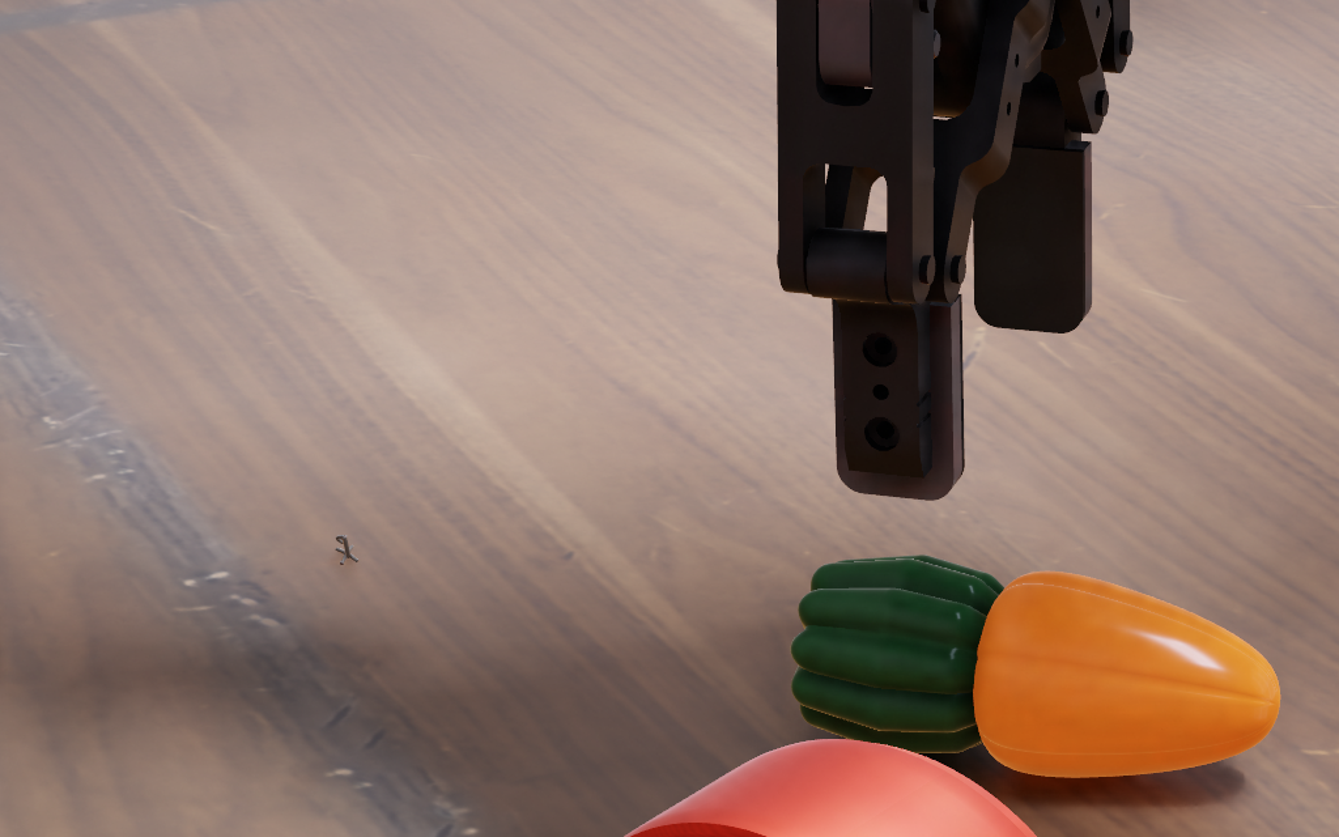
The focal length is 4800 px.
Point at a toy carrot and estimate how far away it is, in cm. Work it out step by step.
Pixel: (1033, 695)
Opposite edges: (804, 628), (1277, 715)
Size in pixels = √((1277 − 804)² + (715 − 628)²) = 481 px
Real size ≈ 9.2 cm
Distance = focal length × real size ÷ size in pixels = 4800 × 9.2 ÷ 481 = 91.8 cm
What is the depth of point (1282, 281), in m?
1.171
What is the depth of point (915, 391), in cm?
84.4
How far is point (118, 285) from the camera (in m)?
1.199
